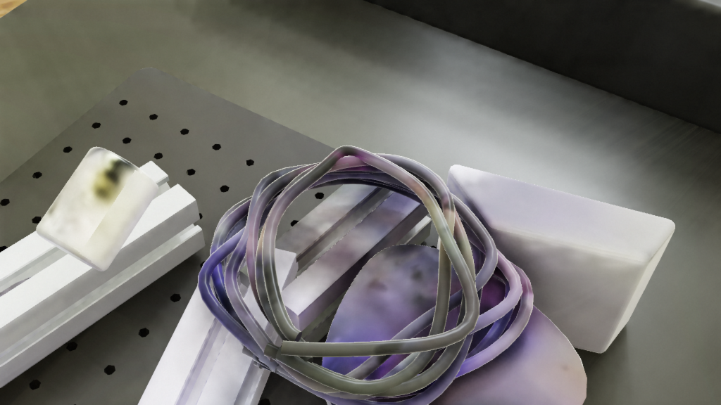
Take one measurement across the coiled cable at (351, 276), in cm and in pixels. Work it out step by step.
True size ~ 13.2 cm
Opposite edges: (265, 176), (447, 387)
Apparent size = sqrt((447 - 265)**2 + (387 - 176)**2) = 279 px
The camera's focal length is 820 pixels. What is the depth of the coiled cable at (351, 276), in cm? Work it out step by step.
Depth = focal length * true size / apparent size = 820 * 13.2 / 279 = 38.8 cm
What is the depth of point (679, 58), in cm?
52.4
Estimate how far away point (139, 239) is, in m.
0.409
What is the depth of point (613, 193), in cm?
51.2
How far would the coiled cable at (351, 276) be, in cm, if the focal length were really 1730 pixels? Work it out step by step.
Depth = focal length * true size / apparent size = 1730 * 13.2 / 279 = 81.8 cm
